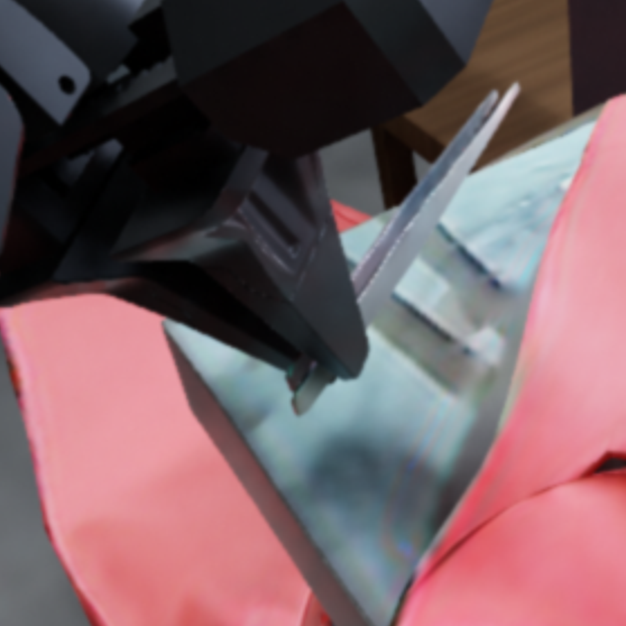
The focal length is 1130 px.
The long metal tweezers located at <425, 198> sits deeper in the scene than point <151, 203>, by 3.6 in.
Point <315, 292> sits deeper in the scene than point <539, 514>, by 1.3 in.
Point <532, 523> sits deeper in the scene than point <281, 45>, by 2.1 in.
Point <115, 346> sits 27.1 in from the camera.
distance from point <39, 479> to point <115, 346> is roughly 3.6 in
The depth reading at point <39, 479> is 26.1 in.
